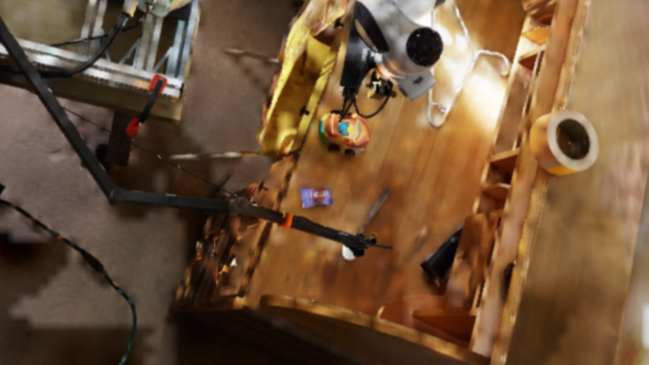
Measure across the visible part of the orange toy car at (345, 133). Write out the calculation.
Real size ≈ 12.0 cm
Opposite edges: (318, 129), (370, 137)
Size in pixels = √((370 − 318)² + (137 − 129)²) = 53 px
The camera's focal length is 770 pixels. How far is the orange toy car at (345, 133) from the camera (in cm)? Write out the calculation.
Distance = focal length × real size ÷ size in pixels = 770 × 12.0 ÷ 53 = 174.3 cm
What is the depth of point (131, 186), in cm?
234.6
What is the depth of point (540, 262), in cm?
138.8
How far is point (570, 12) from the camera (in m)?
1.65
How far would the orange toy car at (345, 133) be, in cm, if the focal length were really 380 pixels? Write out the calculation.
Distance = focal length × real size ÷ size in pixels = 380 × 12.0 ÷ 53 = 86.0 cm
